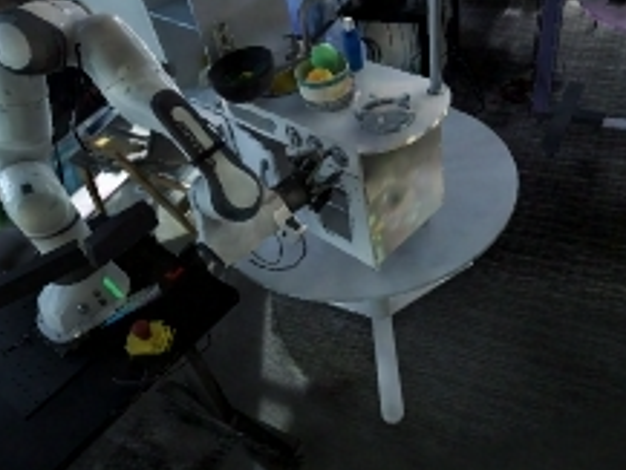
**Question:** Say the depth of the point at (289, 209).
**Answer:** 1.13 m.

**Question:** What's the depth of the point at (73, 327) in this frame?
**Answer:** 1.29 m.

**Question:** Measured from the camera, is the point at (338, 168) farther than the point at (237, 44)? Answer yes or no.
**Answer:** No.

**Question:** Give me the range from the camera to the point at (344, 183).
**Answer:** 1.27 m.

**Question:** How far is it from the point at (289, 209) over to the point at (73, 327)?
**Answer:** 0.59 m.

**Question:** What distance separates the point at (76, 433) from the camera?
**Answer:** 1.14 m.

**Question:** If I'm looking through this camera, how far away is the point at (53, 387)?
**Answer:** 1.22 m.

